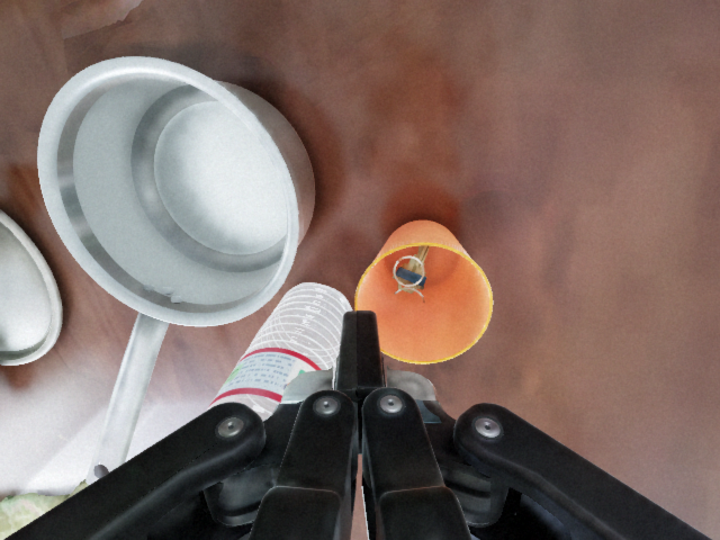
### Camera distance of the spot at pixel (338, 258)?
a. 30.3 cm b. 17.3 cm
a

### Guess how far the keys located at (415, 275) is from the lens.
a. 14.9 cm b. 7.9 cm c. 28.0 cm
c

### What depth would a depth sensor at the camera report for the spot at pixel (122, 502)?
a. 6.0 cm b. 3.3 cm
a

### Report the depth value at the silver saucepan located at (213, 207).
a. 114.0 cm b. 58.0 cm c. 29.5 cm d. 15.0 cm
c

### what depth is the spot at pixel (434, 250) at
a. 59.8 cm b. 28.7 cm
b

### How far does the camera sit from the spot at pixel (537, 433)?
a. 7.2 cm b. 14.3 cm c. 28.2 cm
a

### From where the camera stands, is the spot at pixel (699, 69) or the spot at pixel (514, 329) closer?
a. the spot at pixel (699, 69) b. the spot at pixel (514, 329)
a

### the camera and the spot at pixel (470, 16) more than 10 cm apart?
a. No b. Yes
b

